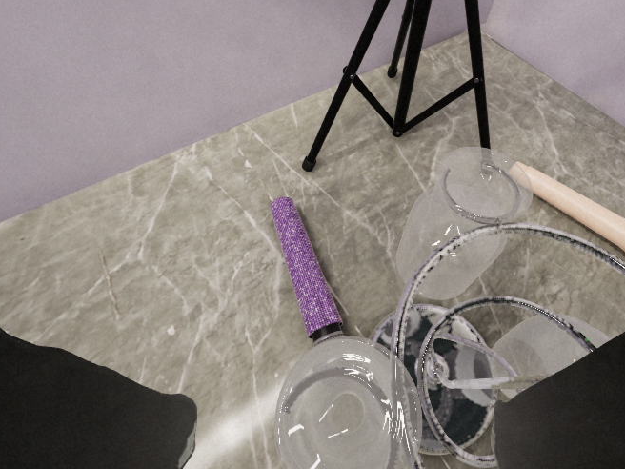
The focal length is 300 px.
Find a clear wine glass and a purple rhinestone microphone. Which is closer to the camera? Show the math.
Clear wine glass: pixel (357, 424), depth ≈ 11.3 cm
Purple rhinestone microphone: pixel (316, 313), depth ≈ 32.4 cm
Comparison: 11.3 < 32.4
Closer to the camera: clear wine glass
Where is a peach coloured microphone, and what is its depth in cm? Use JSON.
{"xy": [613, 230], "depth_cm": 40.2}
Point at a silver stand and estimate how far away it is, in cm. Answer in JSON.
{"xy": [438, 349], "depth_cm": 32.9}
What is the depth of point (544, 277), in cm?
39.8
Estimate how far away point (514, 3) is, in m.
0.657
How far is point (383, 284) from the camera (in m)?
0.387
